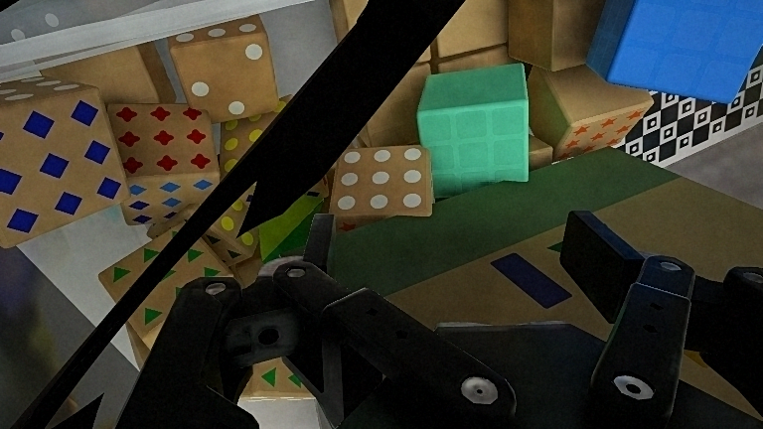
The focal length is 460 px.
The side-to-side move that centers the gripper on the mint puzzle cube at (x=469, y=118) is 0.027 meters to the right.
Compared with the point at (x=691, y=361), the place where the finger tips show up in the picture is higher.
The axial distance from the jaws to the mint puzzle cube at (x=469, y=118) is 0.088 meters.
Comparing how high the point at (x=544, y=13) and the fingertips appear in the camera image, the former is higher.
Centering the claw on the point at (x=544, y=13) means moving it 0.078 meters to the right and 0.073 meters up.
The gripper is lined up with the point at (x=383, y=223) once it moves 0.021 meters to the left and 0.024 meters down.
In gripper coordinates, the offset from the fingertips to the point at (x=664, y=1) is 0.104 meters to the right, 0.078 meters up and 0.062 meters forward.
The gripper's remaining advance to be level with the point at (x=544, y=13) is 0.134 meters.
